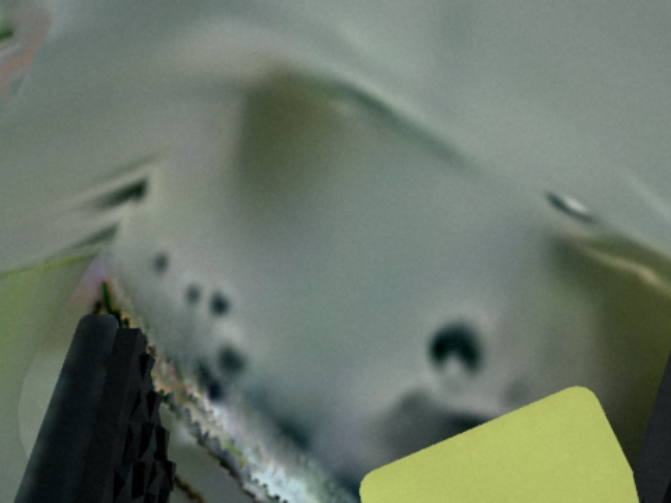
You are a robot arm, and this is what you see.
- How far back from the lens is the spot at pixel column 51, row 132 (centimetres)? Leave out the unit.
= 23.2
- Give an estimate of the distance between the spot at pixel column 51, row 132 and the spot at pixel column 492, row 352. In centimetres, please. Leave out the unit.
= 11.6
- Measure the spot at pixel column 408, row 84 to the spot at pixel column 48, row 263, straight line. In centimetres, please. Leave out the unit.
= 10.1
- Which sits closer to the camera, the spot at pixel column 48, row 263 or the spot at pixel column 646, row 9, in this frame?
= spot at pixel column 646, row 9
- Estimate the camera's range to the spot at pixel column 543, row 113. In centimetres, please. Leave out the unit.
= 22.4
